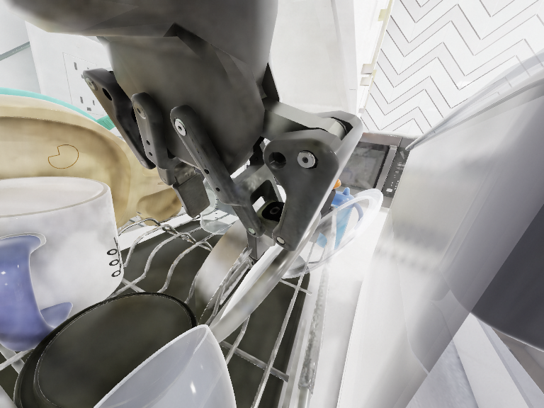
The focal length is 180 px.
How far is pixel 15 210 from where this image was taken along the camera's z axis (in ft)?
0.368

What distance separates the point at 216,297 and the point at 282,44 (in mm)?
415

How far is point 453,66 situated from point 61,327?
5.197 ft

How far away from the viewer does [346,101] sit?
0.529 meters

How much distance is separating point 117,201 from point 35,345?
0.164 m

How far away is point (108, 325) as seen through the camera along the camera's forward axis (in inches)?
4.40

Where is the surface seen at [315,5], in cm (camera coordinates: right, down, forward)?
(5.0, -22.6, 20.0)

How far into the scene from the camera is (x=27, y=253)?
3.70 inches

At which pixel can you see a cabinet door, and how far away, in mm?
[354, 35], 240 mm

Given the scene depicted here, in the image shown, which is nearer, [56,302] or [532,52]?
[56,302]

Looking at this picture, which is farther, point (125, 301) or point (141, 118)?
point (125, 301)

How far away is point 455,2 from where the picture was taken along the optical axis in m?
0.877

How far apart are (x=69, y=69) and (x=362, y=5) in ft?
1.278

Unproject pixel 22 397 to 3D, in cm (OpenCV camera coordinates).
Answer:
(-11.4, 8.8, 8.0)

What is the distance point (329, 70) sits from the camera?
15.02 inches

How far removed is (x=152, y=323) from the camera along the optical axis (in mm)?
122

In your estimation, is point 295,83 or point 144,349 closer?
point 144,349

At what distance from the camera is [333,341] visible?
217mm
